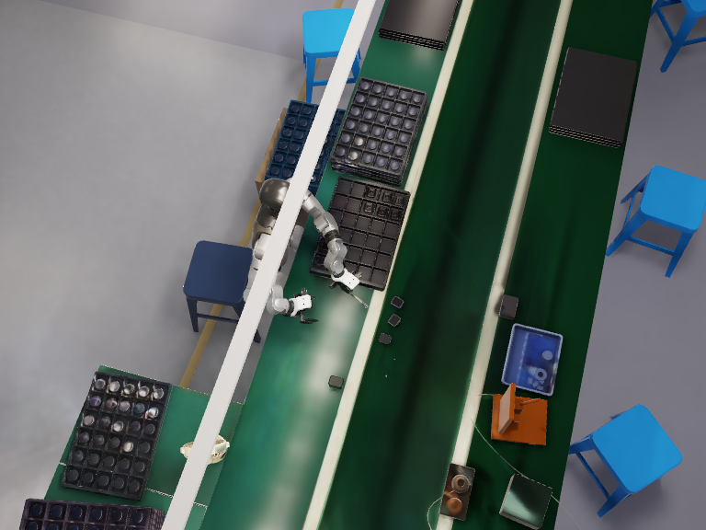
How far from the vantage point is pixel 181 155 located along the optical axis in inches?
169.37

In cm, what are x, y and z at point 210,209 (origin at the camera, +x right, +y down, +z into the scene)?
(-75.9, -29.7, 416.3)

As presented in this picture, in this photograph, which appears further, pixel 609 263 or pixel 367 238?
pixel 609 263

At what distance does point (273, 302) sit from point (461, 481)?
93.3cm

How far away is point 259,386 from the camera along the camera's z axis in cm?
300.4

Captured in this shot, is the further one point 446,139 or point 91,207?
point 91,207

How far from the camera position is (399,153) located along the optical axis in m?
3.297

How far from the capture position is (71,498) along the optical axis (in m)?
2.860

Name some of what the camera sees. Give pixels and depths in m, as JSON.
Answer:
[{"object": "black compartment tray", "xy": [367, 248], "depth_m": 3.206}, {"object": "green conveyor belt", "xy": [450, 259], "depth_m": 3.201}, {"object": "stool", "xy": [224, 271], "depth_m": 3.525}]

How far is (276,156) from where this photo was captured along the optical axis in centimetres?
363.8

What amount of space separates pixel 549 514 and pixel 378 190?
145.5cm

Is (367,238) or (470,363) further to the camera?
(367,238)

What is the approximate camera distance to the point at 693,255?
399.0cm

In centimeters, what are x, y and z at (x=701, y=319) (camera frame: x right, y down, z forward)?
(172.4, 27.0, 385.2)

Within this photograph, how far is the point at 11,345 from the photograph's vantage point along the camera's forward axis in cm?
388.6

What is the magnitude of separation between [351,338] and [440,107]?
1151mm

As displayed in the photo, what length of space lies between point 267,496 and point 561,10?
2569mm

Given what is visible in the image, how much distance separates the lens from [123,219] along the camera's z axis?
4.152 m
